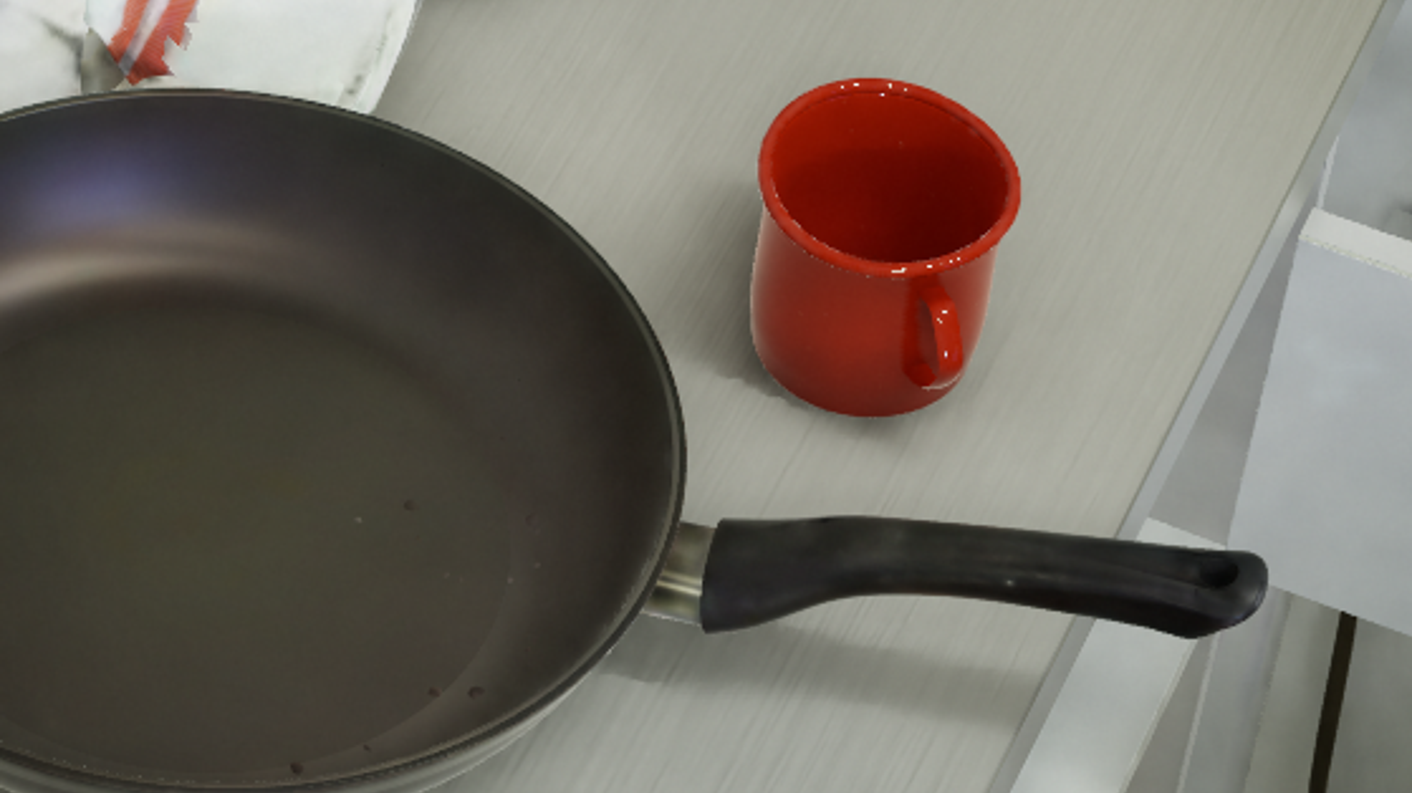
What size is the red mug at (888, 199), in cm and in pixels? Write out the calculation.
Physical size ~ 11.5 cm
Edges: (876, 416), (895, 81)
Size in the image = sqrt((895 - 876)**2 + (416 - 81)**2) = 336 px
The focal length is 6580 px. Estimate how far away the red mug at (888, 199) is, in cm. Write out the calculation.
Distance = focal length * physical size / size in the image = 6580 * 11.5 / 336 = 225.2 cm
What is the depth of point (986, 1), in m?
2.401
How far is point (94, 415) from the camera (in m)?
2.204
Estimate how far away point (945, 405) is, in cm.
226.0
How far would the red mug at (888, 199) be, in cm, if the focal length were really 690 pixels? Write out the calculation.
Distance = focal length * physical size / size in the image = 690 * 11.5 / 336 = 23.6 cm
